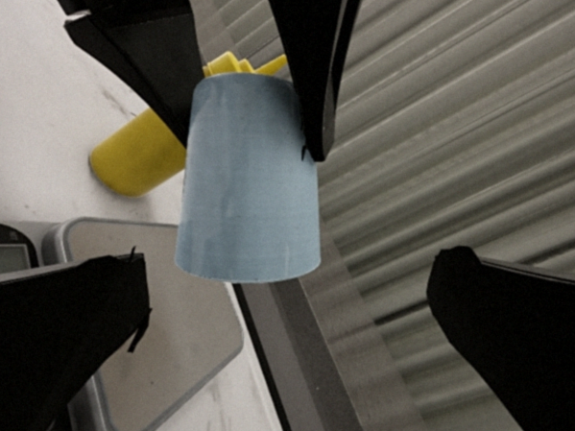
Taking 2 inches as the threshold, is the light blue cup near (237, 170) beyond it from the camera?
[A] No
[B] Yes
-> B
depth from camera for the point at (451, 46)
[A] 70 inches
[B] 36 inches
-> B
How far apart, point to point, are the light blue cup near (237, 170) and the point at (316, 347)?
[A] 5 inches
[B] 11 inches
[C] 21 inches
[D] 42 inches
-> B
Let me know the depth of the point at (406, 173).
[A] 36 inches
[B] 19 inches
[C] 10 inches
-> A
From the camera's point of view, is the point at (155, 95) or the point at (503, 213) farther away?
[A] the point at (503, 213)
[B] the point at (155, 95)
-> A
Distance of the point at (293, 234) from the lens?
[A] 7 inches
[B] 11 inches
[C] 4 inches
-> C
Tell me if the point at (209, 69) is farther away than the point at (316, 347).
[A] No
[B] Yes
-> A
